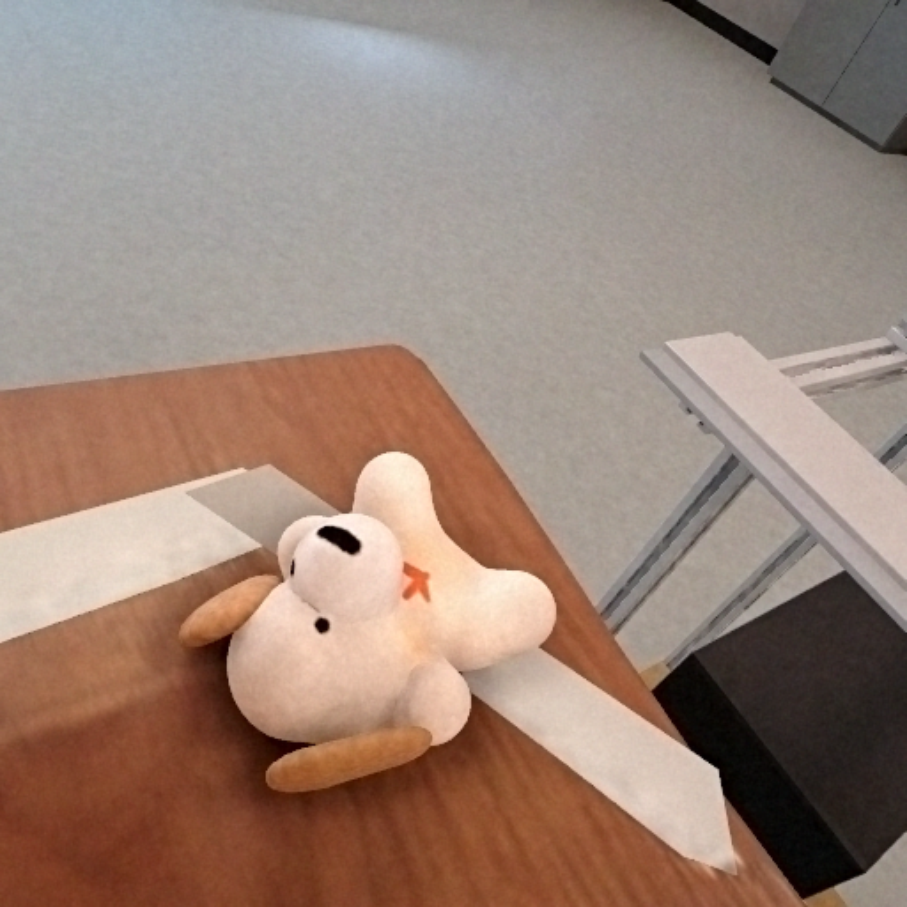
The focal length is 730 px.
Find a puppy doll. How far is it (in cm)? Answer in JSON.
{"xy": [390, 627], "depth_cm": 13.4}
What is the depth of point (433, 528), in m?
0.16
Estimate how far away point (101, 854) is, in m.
0.12
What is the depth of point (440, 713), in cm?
12.7
